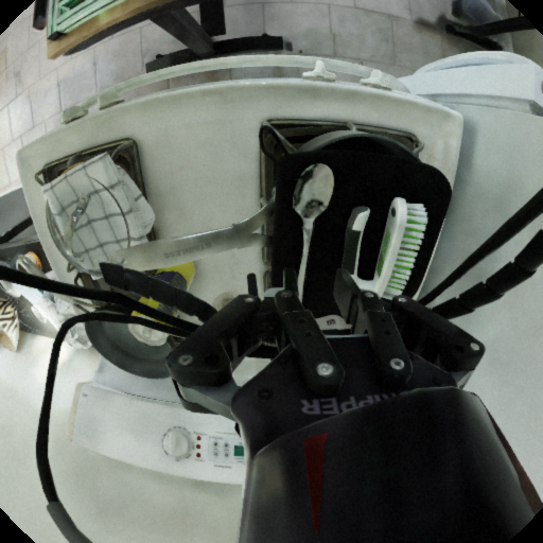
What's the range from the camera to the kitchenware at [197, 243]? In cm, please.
21.1 centimetres.
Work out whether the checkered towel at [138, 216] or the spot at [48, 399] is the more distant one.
The checkered towel at [138, 216].
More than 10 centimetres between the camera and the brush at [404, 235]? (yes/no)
Yes.
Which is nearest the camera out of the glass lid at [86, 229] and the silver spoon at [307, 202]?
The silver spoon.
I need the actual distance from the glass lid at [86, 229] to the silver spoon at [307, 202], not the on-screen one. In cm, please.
29.2 centimetres.
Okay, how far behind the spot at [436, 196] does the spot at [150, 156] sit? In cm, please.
10.1 centimetres.
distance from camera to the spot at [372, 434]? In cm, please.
3.3 centimetres.
